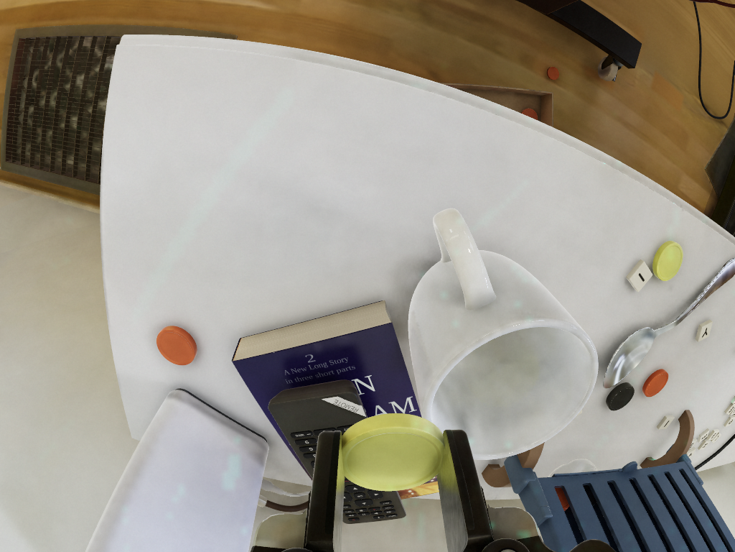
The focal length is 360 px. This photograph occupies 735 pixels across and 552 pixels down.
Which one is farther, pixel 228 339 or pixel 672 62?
pixel 672 62

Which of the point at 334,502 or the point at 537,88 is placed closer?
the point at 334,502

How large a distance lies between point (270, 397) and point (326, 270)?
3.69 inches

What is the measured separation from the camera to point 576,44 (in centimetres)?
66.0

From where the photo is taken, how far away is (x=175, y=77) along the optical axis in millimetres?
170

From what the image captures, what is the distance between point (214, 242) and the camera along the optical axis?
0.214 metres

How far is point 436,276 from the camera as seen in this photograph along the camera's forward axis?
18.6 centimetres

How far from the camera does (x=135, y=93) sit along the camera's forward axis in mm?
171

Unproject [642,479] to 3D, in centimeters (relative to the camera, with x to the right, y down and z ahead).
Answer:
(27.8, 20.6, 25.5)

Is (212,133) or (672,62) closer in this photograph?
(212,133)

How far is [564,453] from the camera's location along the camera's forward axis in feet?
1.038

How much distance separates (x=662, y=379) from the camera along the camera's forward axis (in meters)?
0.272

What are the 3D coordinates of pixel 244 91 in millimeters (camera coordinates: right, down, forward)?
(-68, -102, 177)

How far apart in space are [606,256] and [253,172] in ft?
0.796

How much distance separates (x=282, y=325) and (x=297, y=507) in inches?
8.05

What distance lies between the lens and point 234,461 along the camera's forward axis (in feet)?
0.794

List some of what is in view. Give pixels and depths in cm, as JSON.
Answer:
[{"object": "white mug", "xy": [469, 315], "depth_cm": 14.1}, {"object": "yellow token", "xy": [400, 459], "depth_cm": 9.8}, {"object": "metal utensil", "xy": [645, 336], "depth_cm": 24.9}, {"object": "orange-red token", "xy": [184, 353], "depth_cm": 24.2}]

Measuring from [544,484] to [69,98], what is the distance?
124.0 centimetres
